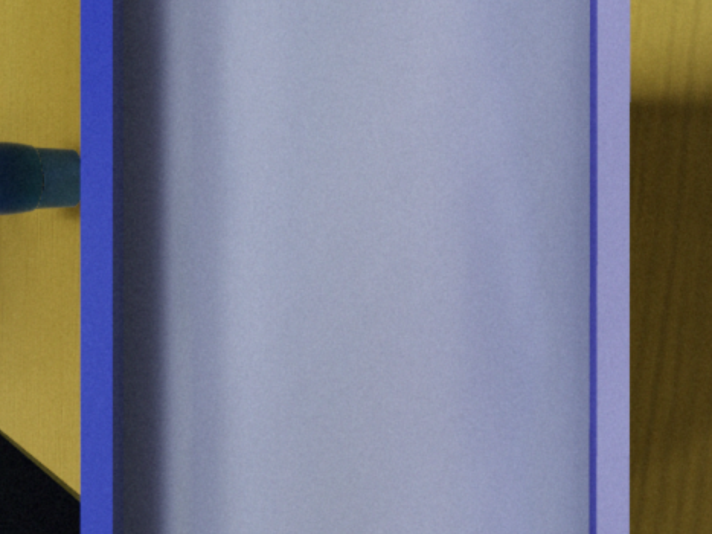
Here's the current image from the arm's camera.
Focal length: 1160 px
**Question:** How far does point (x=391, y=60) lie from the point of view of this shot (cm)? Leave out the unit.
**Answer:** 7.4

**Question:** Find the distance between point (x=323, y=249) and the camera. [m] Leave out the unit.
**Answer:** 0.074

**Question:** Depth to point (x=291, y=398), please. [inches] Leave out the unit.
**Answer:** 2.9

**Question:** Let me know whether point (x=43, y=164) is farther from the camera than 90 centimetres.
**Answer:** nope

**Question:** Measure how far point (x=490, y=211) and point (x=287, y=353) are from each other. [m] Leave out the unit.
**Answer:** 0.016

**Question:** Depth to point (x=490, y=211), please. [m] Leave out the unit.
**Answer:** 0.074

